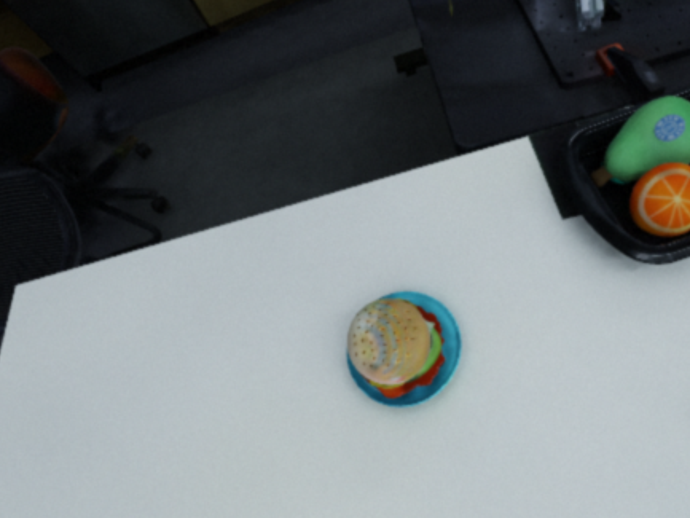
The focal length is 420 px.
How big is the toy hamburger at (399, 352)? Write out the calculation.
Real span: about 7.9 cm
Opposite edges: (379, 299), (413, 388)
Apparent span = sqrt((413 - 379)^2 + (388 - 299)^2) = 95 px
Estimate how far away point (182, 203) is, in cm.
156.6
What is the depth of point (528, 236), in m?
0.389
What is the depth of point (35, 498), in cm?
38.0
